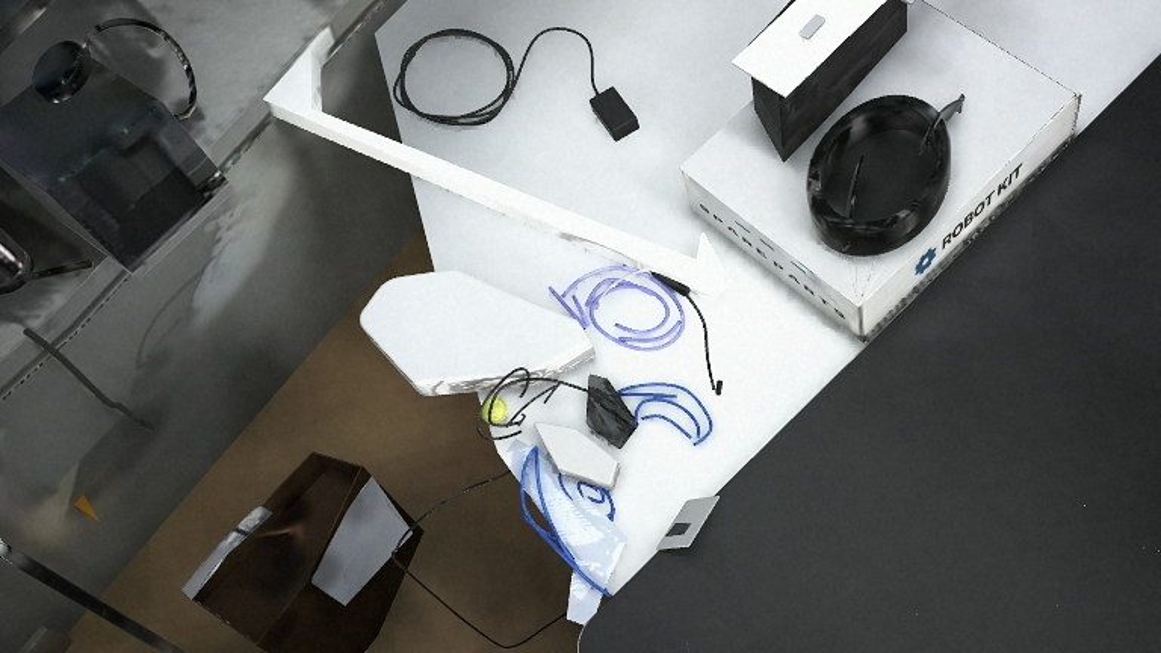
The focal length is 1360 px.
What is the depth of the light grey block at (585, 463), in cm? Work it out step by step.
Real span ≈ 13.8 cm
Opposite edges: (533, 424), (615, 486)
Span in pixels = √((615 - 533)² + (486 - 424)²) = 103 px
Depth = focal length × real span / span in pixels = 1360 × 13.8 / 103 = 182.2 cm
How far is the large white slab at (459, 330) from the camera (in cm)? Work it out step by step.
Real span ≈ 26.9 cm
Opposite edges: (374, 343), (563, 315)
Span in pixels = √((563 - 374)² + (343 - 315)²) = 191 px
Depth = focal length × real span / span in pixels = 1360 × 26.9 / 191 = 191.5 cm
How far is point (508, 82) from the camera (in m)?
2.113
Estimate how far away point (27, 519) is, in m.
2.311
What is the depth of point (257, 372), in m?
2.684
